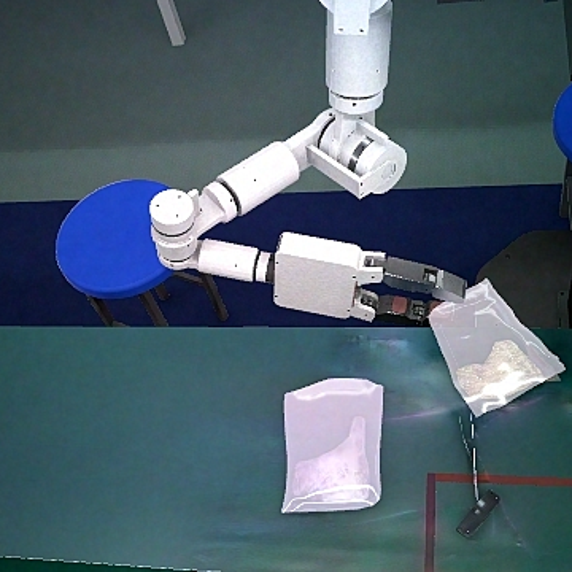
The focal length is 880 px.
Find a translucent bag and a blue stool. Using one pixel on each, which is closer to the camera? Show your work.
Translucent bag: pixel (334, 420), depth ≈ 128.5 cm
Blue stool: pixel (102, 255), depth ≈ 195.9 cm
Depths: 128.5 < 195.9
Answer: translucent bag
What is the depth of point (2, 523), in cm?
132.6
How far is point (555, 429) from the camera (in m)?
1.23
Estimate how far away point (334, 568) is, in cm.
118.8
